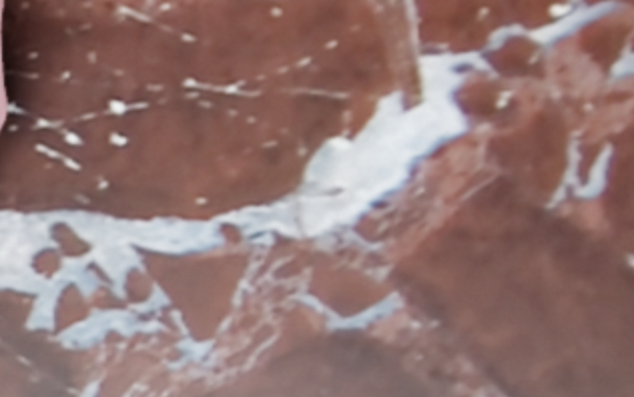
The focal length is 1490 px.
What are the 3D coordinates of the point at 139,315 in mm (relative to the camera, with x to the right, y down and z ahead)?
(-30, 20, 251)

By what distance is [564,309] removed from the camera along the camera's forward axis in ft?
0.825

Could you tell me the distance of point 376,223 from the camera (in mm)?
250

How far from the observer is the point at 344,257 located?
25.0cm

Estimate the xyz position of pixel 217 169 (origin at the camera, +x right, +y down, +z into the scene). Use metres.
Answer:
(-0.017, -0.005, 0.249)

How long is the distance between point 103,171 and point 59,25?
2.5cm

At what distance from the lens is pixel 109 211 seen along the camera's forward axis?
0.249 meters

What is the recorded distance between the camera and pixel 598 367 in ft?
0.828

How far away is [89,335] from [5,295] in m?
0.016

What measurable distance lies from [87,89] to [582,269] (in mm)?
88

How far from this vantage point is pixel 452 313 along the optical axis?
25.1cm

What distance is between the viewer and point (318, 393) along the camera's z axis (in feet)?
0.830

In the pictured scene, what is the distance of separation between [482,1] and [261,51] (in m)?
0.037

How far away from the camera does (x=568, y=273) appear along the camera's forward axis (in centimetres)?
25.1

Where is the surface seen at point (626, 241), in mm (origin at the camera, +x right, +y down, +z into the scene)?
(52, 7, 250)

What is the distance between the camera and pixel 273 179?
0.816ft

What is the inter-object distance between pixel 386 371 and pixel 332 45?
5.6cm

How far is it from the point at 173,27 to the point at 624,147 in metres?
0.078
